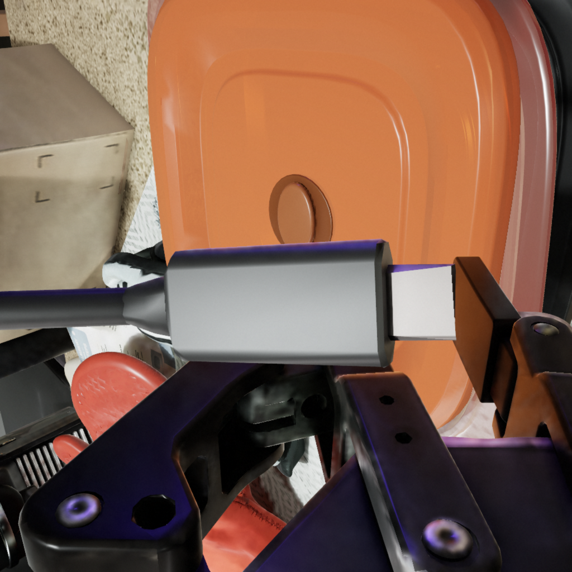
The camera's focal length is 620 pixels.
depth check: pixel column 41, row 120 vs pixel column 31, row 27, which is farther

Pixel column 31, row 27

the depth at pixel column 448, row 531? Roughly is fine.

7 centimeters

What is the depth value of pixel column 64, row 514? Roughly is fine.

8 centimeters

